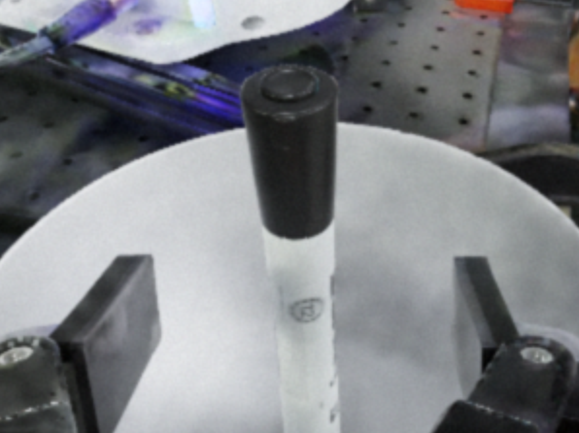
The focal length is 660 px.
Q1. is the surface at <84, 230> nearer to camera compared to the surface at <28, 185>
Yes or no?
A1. Yes

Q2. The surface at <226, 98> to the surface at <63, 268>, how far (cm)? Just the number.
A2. 13.6

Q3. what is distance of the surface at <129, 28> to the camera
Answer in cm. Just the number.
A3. 32.0

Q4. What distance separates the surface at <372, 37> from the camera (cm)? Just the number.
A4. 40.1

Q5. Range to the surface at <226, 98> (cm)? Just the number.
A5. 31.9

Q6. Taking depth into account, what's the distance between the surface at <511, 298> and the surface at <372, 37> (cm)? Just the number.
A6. 23.3

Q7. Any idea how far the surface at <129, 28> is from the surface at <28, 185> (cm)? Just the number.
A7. 8.6

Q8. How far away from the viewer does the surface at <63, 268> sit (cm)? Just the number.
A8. 21.1

